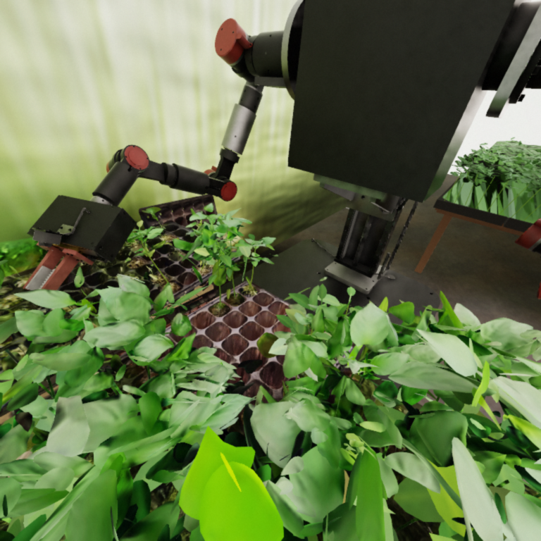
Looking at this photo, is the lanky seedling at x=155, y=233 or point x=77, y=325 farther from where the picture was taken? lanky seedling at x=155, y=233
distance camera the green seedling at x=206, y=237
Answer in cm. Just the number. 39.4
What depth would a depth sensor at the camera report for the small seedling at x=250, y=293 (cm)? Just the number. 52.8
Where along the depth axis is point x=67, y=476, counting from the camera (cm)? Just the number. 13.9
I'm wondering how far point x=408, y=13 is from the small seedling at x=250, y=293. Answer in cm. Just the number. 50.7
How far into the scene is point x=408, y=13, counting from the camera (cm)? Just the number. 32.7
